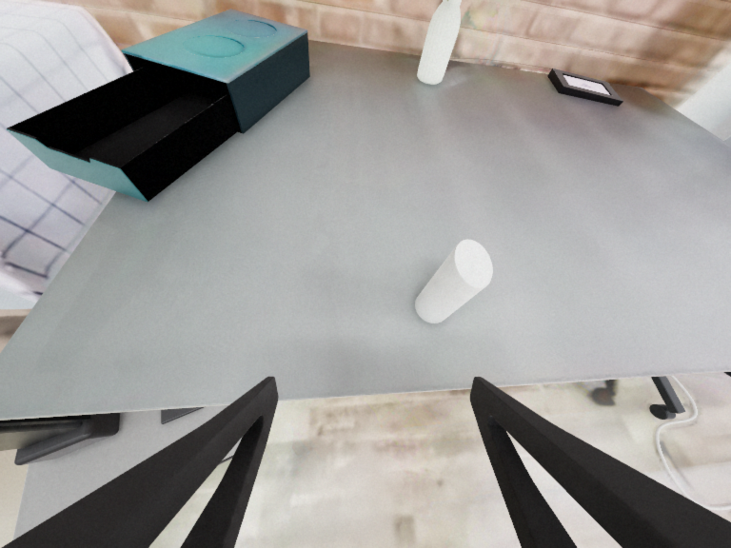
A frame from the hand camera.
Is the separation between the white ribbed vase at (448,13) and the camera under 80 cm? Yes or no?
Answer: yes
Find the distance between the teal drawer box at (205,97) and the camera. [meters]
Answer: 0.375 m
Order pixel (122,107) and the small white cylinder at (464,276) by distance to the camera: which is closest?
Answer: the small white cylinder at (464,276)
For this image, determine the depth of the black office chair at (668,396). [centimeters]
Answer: 89.6 cm
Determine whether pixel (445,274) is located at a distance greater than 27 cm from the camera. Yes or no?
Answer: no
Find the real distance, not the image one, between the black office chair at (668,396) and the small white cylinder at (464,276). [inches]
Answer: 57.0 in
